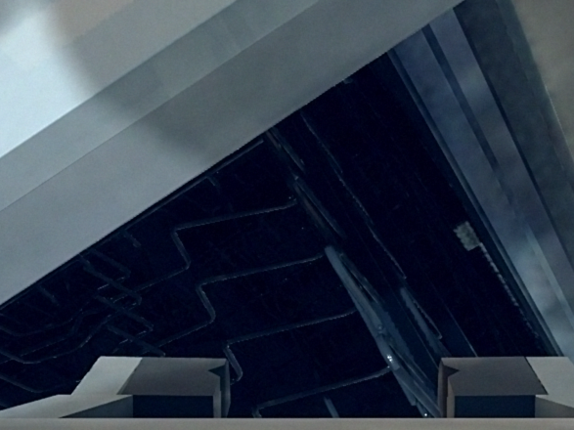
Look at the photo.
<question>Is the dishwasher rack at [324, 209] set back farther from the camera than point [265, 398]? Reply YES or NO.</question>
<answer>NO</answer>
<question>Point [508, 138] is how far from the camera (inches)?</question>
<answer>The camera is separated from point [508, 138] by 16.5 inches.</answer>
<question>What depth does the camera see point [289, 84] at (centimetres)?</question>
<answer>Along the camera's viewing axis, point [289, 84] is 26.2 centimetres out.</answer>
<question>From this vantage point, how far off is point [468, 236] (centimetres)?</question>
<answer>The z-distance from the camera to point [468, 236] is 51.3 centimetres.</answer>
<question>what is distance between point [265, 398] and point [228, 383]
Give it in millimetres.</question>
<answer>The distance from point [265, 398] to point [228, 383] is 817 millimetres.</answer>
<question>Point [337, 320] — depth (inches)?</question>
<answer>The depth of point [337, 320] is 38.8 inches.</answer>
